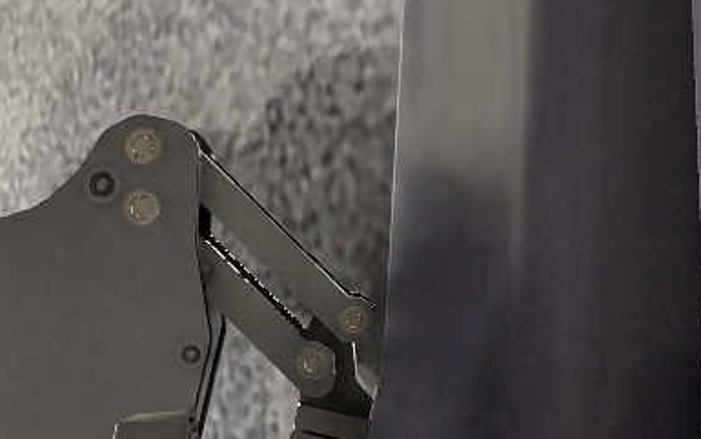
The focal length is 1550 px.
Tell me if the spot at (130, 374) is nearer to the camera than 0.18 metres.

No.

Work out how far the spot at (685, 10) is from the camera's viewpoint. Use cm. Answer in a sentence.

Seen from the camera, the spot at (685, 10) lies at a depth of 18.6 centimetres.

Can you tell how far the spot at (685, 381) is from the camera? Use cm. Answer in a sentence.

The spot at (685, 381) appears at a camera distance of 18.3 centimetres.

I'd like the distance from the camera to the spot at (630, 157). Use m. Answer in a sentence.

The depth of the spot at (630, 157) is 0.183 metres.

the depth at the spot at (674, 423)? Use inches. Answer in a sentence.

The camera sees the spot at (674, 423) at a depth of 7.2 inches.

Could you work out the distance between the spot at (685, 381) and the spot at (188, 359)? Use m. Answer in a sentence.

As the crow flies, the spot at (685, 381) to the spot at (188, 359) is 0.097 metres.

